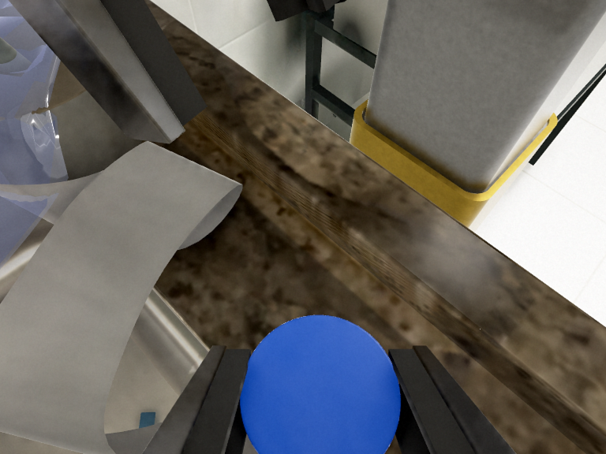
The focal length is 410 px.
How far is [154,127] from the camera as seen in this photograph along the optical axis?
8.2 cm

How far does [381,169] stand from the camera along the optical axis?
0.673ft

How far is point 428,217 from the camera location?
19.2 cm

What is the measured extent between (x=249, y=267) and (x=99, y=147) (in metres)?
0.099

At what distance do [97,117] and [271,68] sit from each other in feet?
2.971

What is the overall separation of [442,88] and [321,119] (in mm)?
1097

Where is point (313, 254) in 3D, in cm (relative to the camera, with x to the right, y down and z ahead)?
(0.5, 1.4, 20.6)

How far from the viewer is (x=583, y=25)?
0.238 metres

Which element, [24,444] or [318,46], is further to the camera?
[318,46]

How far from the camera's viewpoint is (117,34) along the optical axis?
0.073m

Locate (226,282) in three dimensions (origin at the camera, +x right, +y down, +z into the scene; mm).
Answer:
(-37, 27, 197)

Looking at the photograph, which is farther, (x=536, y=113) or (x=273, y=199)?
(x=536, y=113)

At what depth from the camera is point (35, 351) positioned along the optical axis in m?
0.155

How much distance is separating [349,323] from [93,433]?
10.6 centimetres

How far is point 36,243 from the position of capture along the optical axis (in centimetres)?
36.5

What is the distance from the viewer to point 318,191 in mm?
198

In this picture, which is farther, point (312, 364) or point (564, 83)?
point (564, 83)
